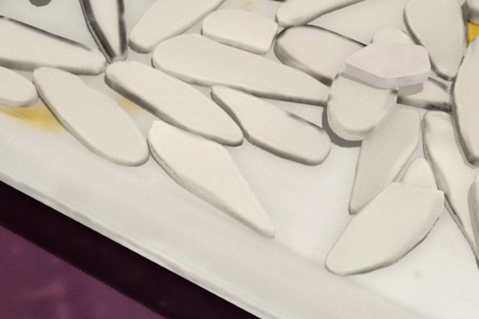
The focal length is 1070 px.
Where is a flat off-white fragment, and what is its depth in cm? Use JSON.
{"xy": [404, 140], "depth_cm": 26.5}
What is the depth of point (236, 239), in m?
0.246
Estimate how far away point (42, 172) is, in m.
0.251
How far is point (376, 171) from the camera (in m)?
0.261
